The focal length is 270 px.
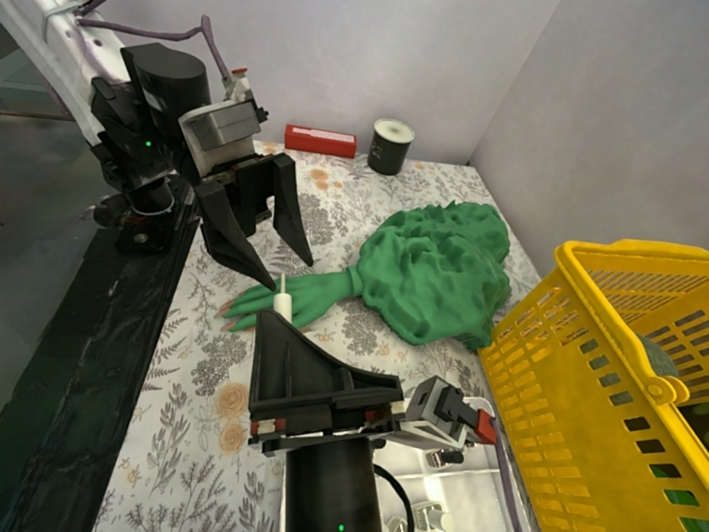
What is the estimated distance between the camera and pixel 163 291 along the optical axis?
41.6cm

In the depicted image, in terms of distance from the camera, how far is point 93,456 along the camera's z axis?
292mm

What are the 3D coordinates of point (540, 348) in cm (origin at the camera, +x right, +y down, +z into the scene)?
(22.3, 9.9, 32.3)

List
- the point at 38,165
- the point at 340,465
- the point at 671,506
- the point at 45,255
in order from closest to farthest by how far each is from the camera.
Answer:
the point at 340,465 < the point at 671,506 < the point at 45,255 < the point at 38,165

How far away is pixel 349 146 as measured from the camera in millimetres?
702

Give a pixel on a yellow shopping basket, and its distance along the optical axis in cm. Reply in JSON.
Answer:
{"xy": [601, 470], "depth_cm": 25.4}

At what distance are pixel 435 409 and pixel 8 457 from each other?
43.4 centimetres

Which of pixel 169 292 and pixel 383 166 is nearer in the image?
pixel 169 292

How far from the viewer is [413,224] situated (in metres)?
0.51

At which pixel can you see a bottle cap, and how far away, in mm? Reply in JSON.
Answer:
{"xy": [283, 302], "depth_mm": 235}

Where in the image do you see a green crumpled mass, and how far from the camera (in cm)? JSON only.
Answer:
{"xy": [458, 252], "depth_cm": 45.1}

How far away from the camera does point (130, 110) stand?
0.29 m

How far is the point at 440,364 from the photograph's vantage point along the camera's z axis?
428 mm

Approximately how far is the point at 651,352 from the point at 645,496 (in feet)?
0.75

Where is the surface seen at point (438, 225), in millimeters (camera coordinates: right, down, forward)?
(159, -76, 509)

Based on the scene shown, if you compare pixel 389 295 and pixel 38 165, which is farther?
pixel 38 165

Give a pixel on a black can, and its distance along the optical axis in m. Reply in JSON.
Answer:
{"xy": [383, 154], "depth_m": 0.669}

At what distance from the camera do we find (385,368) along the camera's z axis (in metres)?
0.41

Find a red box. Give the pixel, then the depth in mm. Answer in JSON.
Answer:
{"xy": [346, 143], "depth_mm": 696}

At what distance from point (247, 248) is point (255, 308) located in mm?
154

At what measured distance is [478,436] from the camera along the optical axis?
19.1 cm

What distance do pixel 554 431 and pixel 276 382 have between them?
31.8 centimetres
